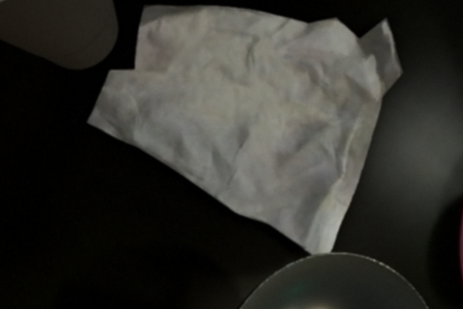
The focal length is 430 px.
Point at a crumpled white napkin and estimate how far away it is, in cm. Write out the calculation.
Pixel: (197, 71)
Edge pixels: (136, 51), (369, 145)
Apparent size = sqrt((369 - 136)^2 + (145 - 51)^2) = 251 px
Real size: about 18.4 cm
Distance = focal length * real size / apparent size = 430 * 18.4 / 251 = 31.5 cm
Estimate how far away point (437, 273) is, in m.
0.31
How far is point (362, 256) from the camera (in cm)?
19.1
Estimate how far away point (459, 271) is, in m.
0.31
